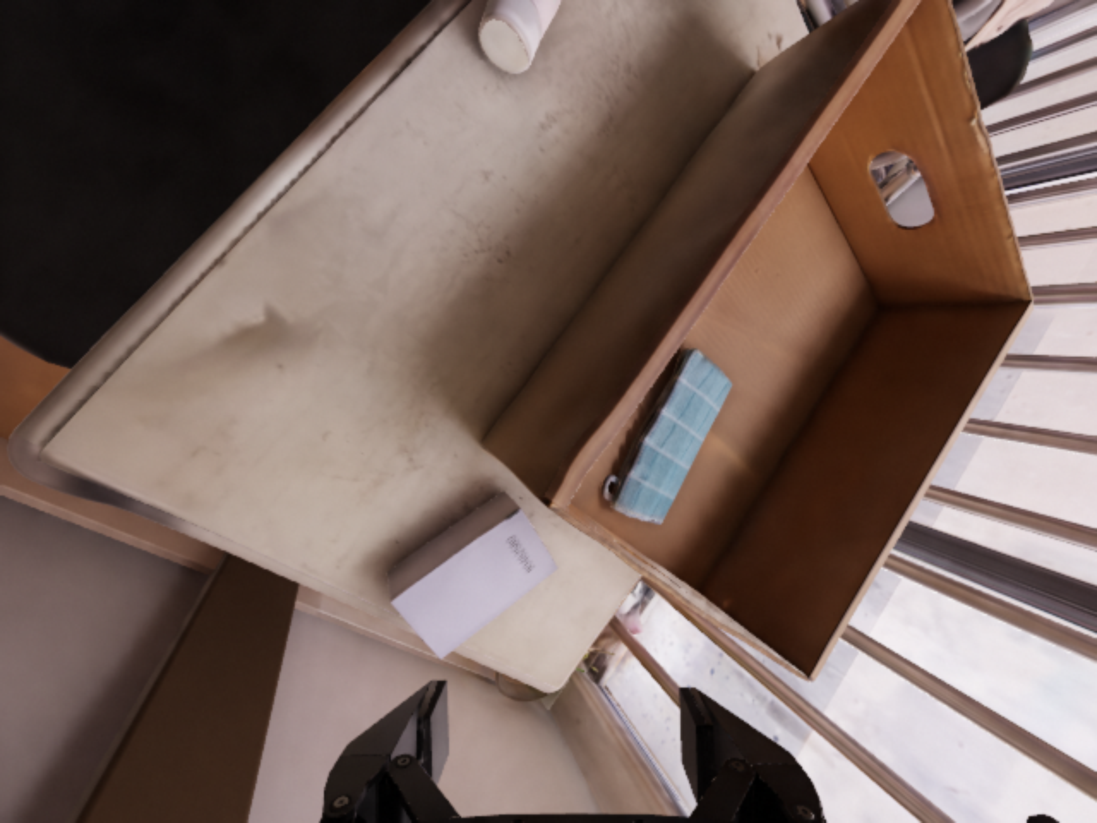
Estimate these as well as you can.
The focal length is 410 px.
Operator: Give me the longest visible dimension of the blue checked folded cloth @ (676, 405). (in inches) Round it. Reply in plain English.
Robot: From one end to the other, the blue checked folded cloth @ (676, 405) is roughly 5 in.
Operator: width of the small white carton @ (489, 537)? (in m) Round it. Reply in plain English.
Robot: The width across the small white carton @ (489, 537) works out to 0.06 m.
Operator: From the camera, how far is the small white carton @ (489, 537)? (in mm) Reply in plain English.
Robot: Measured from the camera, the small white carton @ (489, 537) is 249 mm away.
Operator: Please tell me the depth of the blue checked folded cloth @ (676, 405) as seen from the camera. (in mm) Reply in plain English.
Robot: The blue checked folded cloth @ (676, 405) is at a depth of 310 mm.
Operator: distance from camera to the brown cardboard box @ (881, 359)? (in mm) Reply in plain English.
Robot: Seen from the camera, the brown cardboard box @ (881, 359) lies at a depth of 382 mm.
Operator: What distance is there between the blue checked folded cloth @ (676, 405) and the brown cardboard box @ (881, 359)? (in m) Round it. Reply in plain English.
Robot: The distance separating the blue checked folded cloth @ (676, 405) and the brown cardboard box @ (881, 359) is roughly 0.23 m.
